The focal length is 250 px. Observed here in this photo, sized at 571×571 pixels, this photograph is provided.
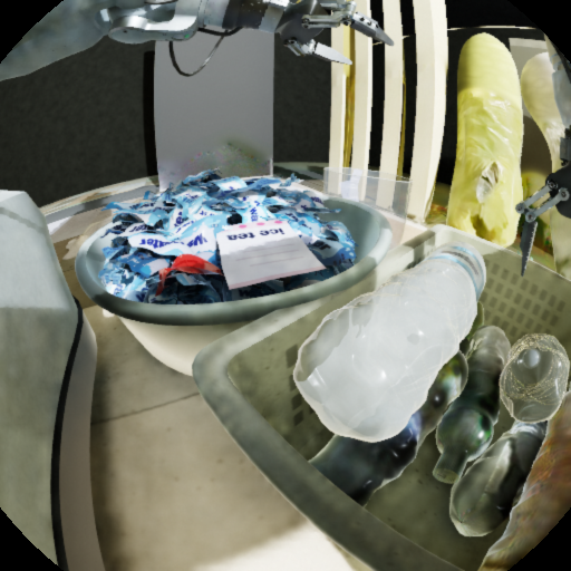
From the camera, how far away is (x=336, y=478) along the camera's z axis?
131mm

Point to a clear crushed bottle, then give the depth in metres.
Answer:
(533, 359), 0.117 metres

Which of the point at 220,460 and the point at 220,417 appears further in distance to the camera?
the point at 220,460

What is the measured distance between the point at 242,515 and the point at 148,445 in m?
0.12

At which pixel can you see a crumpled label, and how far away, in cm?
(194, 226), 25.2 cm

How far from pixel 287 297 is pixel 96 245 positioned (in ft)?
1.01

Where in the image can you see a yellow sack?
(487, 200)

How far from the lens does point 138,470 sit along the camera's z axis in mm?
164

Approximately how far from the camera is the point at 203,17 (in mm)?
145

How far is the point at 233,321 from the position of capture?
160 mm

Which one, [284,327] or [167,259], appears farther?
[167,259]

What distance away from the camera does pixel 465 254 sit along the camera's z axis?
0.23 metres

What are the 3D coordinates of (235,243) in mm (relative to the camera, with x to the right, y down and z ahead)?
(-48, -41, 238)

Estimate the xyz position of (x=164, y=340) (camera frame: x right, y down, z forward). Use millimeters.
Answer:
(-112, 51, 209)

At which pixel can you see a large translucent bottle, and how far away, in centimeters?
[368, 363], 12.2 centimeters

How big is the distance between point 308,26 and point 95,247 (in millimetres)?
394

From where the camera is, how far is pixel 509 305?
28.2cm

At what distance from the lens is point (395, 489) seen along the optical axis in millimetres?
155

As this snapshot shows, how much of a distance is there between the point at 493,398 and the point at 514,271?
0.23 meters

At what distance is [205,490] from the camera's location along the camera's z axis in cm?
16.1

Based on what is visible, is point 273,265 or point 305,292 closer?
point 305,292
